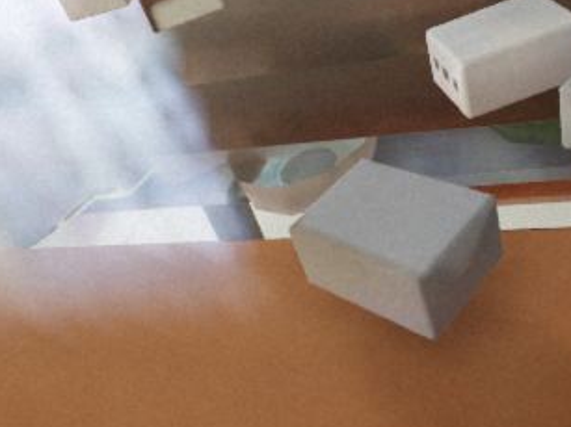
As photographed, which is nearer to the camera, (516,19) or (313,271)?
(313,271)

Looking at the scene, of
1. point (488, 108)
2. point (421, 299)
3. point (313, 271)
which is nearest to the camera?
point (421, 299)

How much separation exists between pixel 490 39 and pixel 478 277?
0.229ft

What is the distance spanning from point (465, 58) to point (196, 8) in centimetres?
15.6

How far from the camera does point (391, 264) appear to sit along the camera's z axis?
112 mm

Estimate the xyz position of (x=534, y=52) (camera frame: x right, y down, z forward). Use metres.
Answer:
(0.061, -0.039, 0.158)

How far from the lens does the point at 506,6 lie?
6.77 inches

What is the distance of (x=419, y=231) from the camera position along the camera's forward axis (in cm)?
11.6

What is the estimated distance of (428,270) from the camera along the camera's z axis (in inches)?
4.28

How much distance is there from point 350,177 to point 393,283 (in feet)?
0.098

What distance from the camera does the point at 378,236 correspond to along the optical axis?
0.389 feet

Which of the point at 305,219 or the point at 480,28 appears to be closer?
the point at 305,219

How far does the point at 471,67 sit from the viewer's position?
0.157 meters

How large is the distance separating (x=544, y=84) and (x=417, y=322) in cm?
8.2

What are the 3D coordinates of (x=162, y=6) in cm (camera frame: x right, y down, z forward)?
(-5.1, -8.7, 27.8)

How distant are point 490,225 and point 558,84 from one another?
0.066 metres

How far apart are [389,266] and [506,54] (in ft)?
0.245

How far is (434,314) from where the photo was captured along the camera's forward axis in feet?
0.371

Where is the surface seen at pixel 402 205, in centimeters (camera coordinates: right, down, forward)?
(2.2, -0.2, 12.3)

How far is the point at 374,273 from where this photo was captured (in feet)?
0.380

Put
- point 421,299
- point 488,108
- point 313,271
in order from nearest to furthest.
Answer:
point 421,299
point 313,271
point 488,108

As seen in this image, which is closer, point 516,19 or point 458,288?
point 458,288

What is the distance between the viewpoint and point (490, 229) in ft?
0.391
